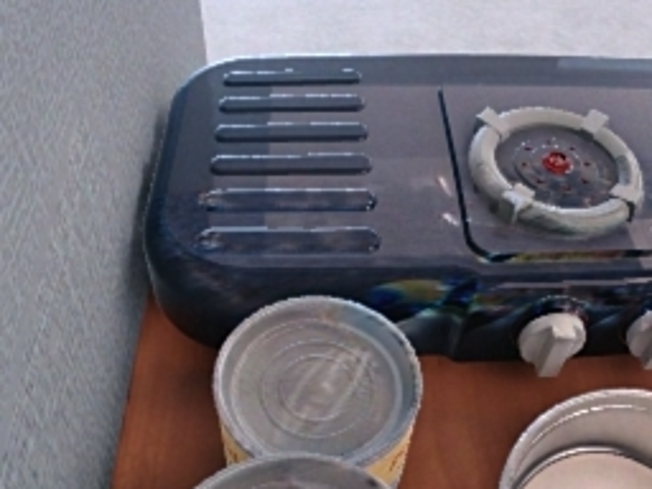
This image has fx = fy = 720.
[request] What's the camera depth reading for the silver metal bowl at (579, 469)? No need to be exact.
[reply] Roughly 10 in
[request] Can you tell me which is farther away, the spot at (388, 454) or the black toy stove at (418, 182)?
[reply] The black toy stove at (418, 182)
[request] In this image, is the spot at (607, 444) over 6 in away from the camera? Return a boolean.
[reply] True
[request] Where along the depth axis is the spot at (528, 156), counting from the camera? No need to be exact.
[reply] Roughly 12 in
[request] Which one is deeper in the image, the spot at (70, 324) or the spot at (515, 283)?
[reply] The spot at (515, 283)
